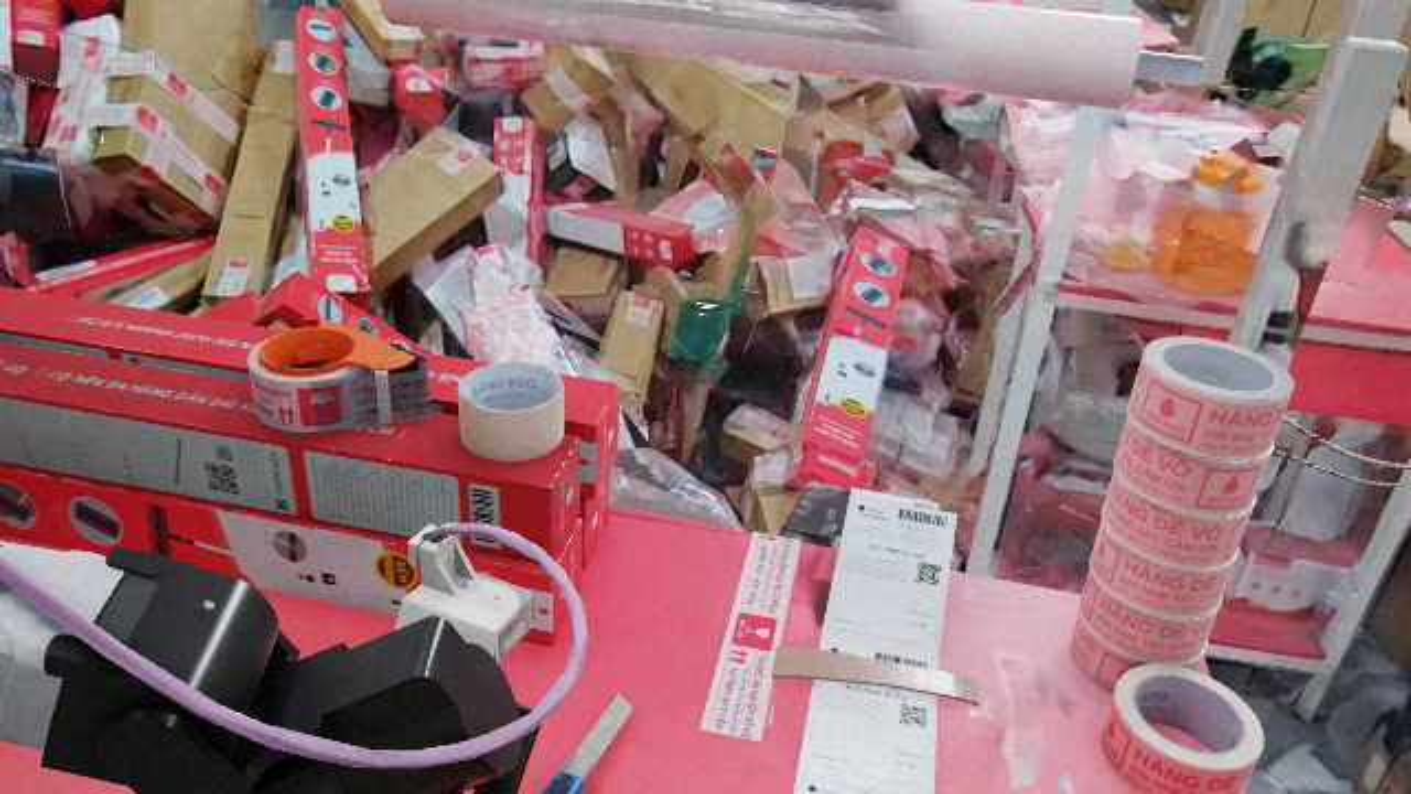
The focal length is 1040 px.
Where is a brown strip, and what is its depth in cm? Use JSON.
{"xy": [878, 676], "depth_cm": 86.7}
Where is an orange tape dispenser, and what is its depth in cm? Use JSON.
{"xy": [336, 367], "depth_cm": 85.0}
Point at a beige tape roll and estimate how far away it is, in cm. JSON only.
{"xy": [497, 426], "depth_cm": 82.3}
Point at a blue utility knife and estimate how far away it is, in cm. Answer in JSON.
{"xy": [580, 762], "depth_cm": 76.0}
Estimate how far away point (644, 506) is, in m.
1.055
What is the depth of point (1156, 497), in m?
0.769
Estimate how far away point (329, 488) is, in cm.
85.6
